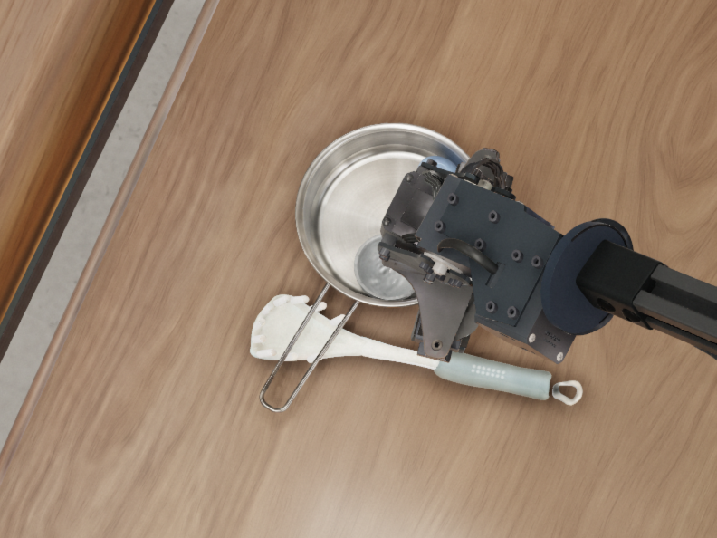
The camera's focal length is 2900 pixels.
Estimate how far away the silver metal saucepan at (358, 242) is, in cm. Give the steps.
True span ≈ 13.4 cm
Endpoints: (315, 366), (401, 123)
Span in the image = √((401 − 315)² + (366 − 123)²) = 258 px
Distance from the camera = focal length × true span ÷ span in the image = 2900 × 13.4 ÷ 258 = 150.6 cm
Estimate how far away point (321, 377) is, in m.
1.472
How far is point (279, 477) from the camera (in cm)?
146.0
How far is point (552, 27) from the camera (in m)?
1.511
